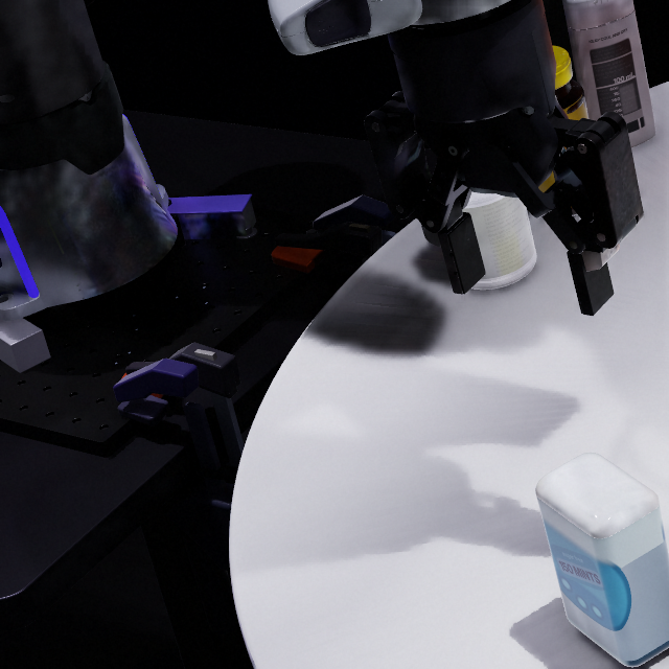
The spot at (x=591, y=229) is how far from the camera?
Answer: 3.5 feet
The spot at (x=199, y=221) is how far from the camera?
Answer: 5.6 feet
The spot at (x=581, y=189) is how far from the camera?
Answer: 3.6 feet
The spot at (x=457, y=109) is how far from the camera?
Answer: 3.4 feet
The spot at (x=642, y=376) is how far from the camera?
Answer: 4.3 feet
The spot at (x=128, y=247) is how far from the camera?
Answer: 5.3 feet
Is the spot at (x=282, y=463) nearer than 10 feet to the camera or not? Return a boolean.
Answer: true
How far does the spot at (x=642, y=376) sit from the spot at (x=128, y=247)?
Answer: 1.5 feet
